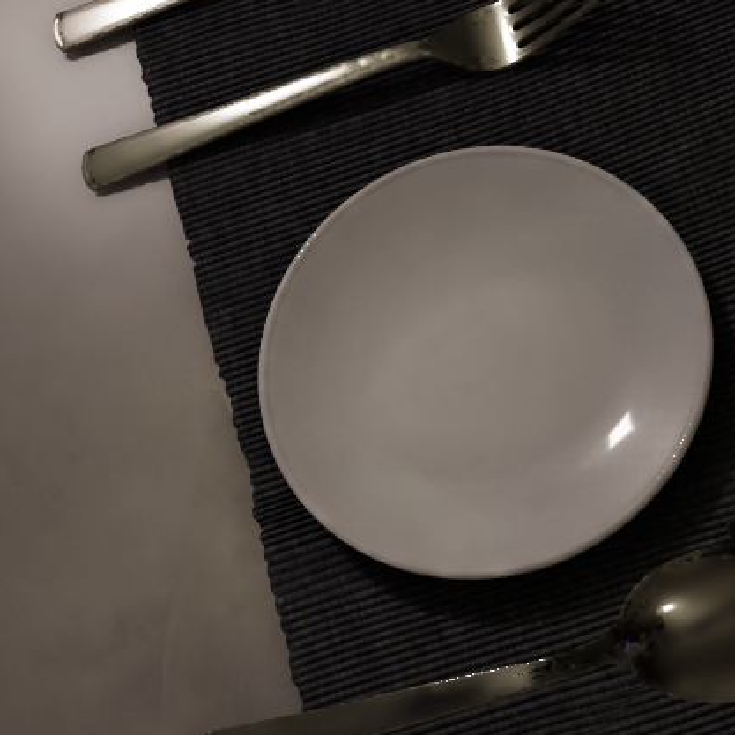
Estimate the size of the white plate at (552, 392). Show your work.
True size: about 13.9 cm
Opposite edges: (259, 363), (711, 363)
Size in pixels = 711 - 259 = 452 px
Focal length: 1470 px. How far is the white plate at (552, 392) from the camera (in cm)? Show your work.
Depth = focal length * true size / size in pixels = 1470 * 13.9 / 452 = 45.2 cm
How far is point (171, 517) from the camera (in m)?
0.468
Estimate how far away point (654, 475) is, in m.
0.426
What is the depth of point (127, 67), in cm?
51.5
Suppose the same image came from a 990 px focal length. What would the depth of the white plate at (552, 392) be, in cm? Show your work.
Depth = focal length * true size / size in pixels = 990 * 13.9 / 452 = 30.4 cm
